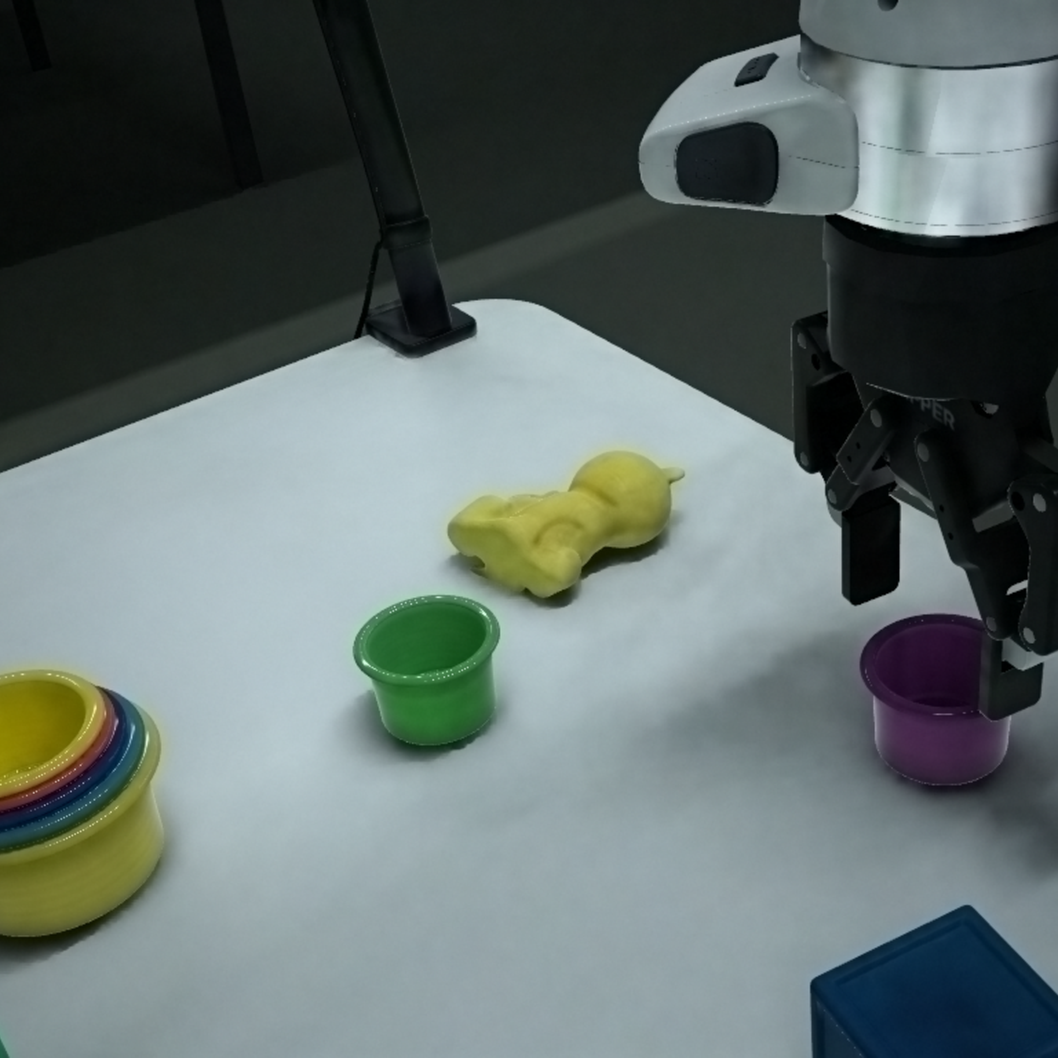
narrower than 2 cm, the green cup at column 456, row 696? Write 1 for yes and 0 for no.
0
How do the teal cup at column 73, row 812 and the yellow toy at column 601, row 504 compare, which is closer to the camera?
The teal cup.
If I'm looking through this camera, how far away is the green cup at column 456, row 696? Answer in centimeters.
~59.8 cm.
